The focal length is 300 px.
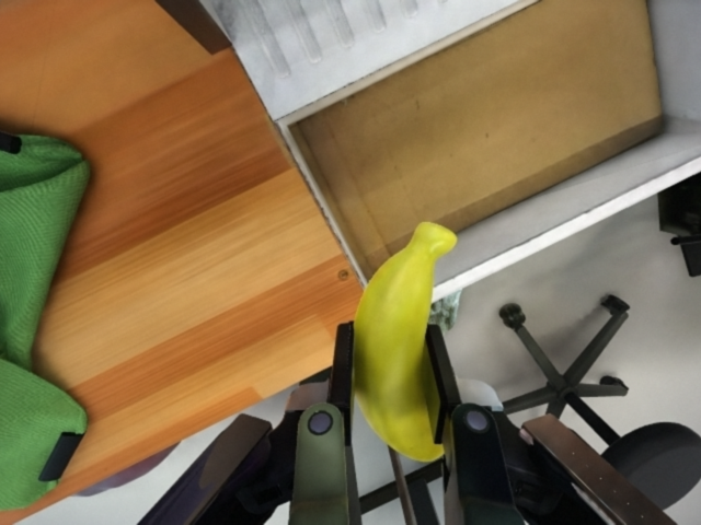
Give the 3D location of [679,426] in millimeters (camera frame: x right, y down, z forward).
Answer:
(765, 380, 649)

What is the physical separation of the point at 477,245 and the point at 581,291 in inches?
37.52

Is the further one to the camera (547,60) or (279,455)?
(547,60)

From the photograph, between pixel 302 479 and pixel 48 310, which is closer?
pixel 302 479

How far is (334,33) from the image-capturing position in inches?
6.09

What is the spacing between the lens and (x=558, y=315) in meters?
0.967

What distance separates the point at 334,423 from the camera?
0.081 m

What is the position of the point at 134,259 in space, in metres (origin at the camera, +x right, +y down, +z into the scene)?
(-0.124, -0.002, 0.186)

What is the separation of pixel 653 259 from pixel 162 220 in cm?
133.5

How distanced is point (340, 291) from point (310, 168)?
0.373ft

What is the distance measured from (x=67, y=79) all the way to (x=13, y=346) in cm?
14.9

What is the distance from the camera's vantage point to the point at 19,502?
22.6 centimetres

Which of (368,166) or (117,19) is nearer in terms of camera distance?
(117,19)

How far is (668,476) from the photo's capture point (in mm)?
656

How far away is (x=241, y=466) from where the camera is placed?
73 mm

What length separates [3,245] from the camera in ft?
0.550

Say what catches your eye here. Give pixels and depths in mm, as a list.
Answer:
- yellow banana (391, 328): 103 mm
- stool (670, 467): 643 mm

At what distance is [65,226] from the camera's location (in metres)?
0.168
